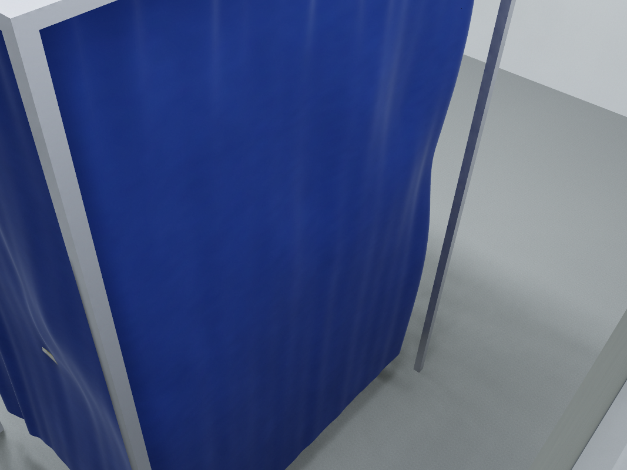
the depth at the spot at [19, 321] (m)? Just the number. -> 1.58
How far does the spot at [174, 400] sit from the spot at [110, 413] (m)? Just the number. -> 0.13
The spot at [174, 400] and the spot at [429, 282]: which one is nearer to the camera? -> spot at [174, 400]
Answer this for the image: the spot at [14, 222] closer to the camera than the spot at [538, 432]? Yes or no? -> yes
Tell me the distance from the camera to the spot at [77, 357]. Give it in m. Just the number. -> 1.25
Depth of the spot at [110, 413] from the viewer (m)? Just the number. -> 1.31
